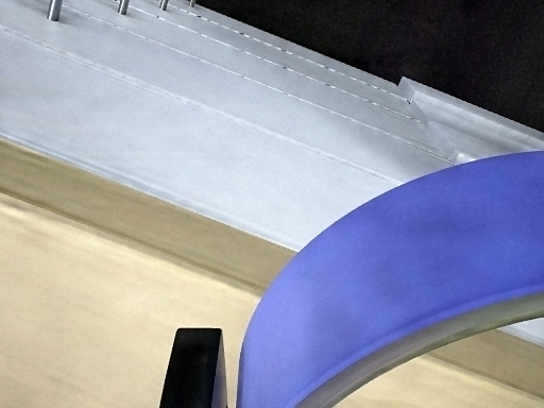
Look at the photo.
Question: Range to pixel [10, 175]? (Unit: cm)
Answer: 16.9

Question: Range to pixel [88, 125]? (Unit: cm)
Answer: 23.9

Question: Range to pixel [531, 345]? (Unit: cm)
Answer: 19.6

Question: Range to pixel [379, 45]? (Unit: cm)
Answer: 97.0

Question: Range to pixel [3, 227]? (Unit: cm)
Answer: 16.3

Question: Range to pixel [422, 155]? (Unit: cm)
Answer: 44.4

